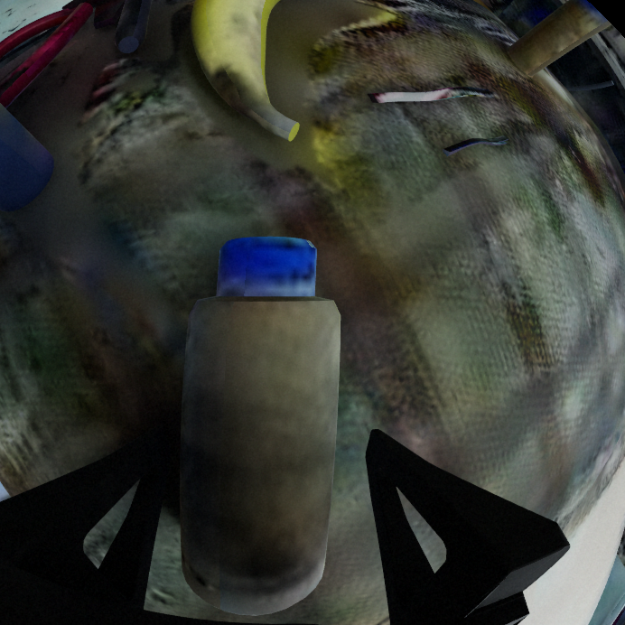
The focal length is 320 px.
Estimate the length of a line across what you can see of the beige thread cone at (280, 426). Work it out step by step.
True span ≈ 4.9 cm
Edges: (180, 421), (336, 429)
Span in pixels = √((336 − 180)² + (429 − 421)²) = 156 px
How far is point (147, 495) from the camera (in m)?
0.093
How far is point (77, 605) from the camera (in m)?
0.029
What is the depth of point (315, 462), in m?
0.090
